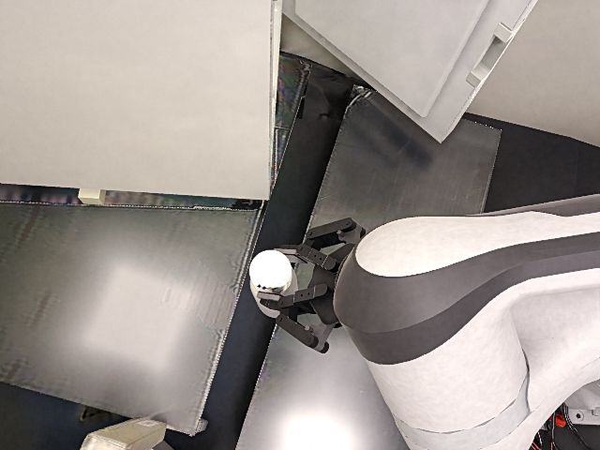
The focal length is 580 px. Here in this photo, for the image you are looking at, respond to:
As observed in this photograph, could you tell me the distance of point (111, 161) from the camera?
0.73 metres

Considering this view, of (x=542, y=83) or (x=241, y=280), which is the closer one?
(x=241, y=280)

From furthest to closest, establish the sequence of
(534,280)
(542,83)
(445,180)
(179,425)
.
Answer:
(542,83) > (445,180) > (179,425) > (534,280)

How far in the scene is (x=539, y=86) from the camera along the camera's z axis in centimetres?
101.5

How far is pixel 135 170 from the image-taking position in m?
0.75

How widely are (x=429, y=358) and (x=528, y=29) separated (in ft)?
2.43

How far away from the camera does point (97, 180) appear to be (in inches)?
31.26

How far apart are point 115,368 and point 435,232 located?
601mm

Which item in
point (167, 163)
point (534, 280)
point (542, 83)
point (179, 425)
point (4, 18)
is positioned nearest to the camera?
point (534, 280)

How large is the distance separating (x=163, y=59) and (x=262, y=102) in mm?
109

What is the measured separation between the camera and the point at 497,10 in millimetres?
621

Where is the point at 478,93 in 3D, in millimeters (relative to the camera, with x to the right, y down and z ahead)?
(333, -245, 1074)

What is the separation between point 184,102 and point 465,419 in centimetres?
40.0

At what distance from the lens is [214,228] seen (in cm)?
86.3

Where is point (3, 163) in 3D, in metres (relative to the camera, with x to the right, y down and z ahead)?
(-0.386, -0.080, 0.751)

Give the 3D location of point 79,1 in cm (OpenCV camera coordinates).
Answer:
(-16.8, -17.0, 44.0)

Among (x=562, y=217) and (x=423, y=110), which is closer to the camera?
(x=562, y=217)

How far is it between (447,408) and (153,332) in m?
0.56

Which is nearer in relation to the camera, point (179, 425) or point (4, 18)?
point (4, 18)

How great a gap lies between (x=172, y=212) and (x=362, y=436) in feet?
1.39

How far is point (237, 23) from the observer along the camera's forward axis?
1.515 feet

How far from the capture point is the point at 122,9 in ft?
1.47

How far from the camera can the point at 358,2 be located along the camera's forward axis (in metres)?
0.76
